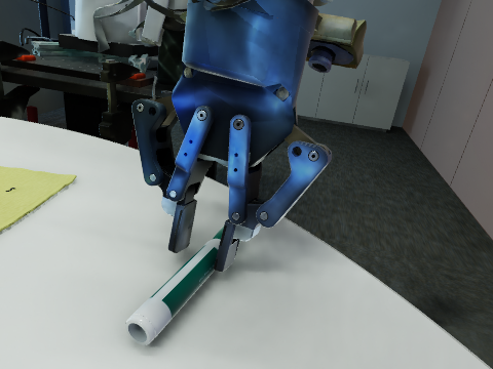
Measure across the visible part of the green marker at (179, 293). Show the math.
Physical size ≈ 1.7 cm
Edge pixels: (167, 280), (187, 301)
Apparent size = √((187 − 167)² + (301 − 280)²) = 29 px
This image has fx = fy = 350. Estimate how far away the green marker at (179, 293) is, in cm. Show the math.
Distance from the camera = focal length × physical size / apparent size = 350 × 1.7 / 29 = 20.5 cm
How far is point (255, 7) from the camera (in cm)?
17.5
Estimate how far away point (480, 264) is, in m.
1.632
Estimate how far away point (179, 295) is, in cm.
20.7
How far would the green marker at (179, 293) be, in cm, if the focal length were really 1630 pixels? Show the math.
Distance from the camera = focal length × physical size / apparent size = 1630 × 1.7 / 29 = 95.6 cm
